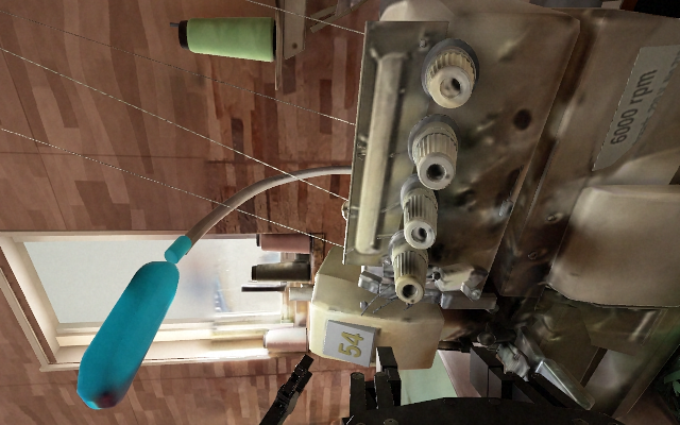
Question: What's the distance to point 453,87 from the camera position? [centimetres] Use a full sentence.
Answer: In camera coordinates, point 453,87 has a depth of 14.9 cm.

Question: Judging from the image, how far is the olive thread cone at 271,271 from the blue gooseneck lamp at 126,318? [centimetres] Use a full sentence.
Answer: The distance separating the olive thread cone at 271,271 and the blue gooseneck lamp at 126,318 is roughly 60.7 cm.

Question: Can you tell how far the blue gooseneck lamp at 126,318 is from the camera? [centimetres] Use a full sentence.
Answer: The blue gooseneck lamp at 126,318 is at a depth of 17.8 cm.

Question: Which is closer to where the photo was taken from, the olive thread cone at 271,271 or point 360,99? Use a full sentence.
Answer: In the depth comparison of the olive thread cone at 271,271 and point 360,99, the closer one is point 360,99.

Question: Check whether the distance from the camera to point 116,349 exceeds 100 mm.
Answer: Yes

